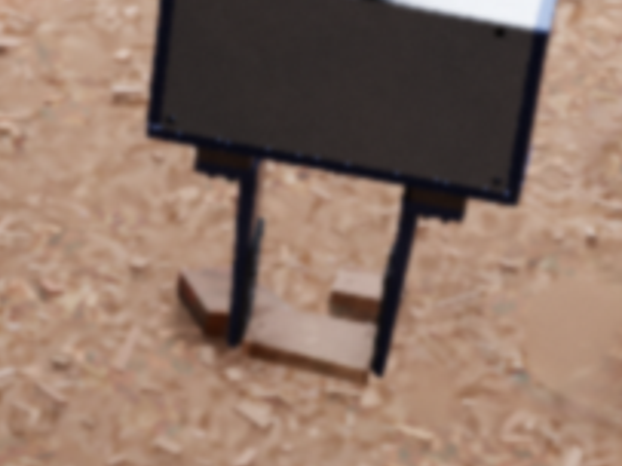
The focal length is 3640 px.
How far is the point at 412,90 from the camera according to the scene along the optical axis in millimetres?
1444

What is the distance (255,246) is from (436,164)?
0.10 metres

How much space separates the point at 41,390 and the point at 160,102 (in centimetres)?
18.8

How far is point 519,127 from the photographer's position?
144.5cm

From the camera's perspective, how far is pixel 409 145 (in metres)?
1.46

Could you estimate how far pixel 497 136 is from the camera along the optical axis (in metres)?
1.45

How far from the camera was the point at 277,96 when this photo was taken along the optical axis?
1.46m

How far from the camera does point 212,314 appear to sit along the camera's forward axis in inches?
64.57

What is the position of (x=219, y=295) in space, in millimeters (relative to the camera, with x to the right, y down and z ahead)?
(-42, 29, 1650)

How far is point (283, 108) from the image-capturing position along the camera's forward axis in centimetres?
145.8

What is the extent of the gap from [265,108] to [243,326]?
0.11m

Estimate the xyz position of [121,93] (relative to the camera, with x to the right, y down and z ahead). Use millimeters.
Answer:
(-94, -69, 1807)

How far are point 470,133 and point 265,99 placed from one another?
0.273 ft

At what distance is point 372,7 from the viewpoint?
4.680 ft
